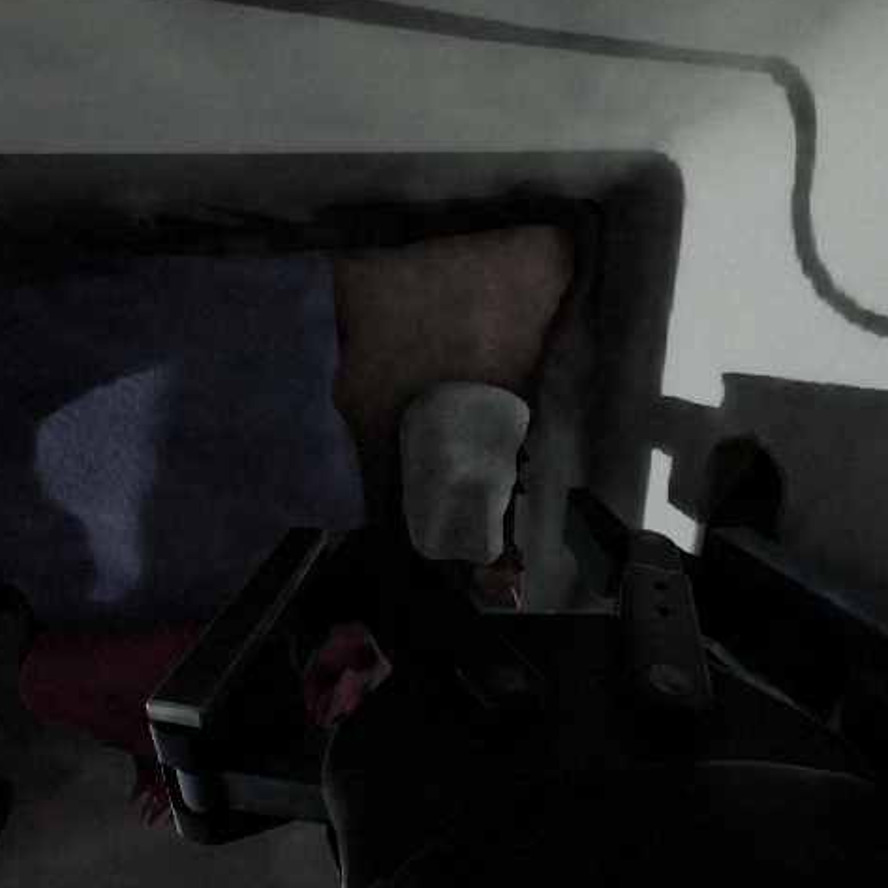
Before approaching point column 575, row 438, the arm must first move 6.3 centimeters right and 0.4 centimeters up.
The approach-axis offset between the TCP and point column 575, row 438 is 7.9 centimeters.
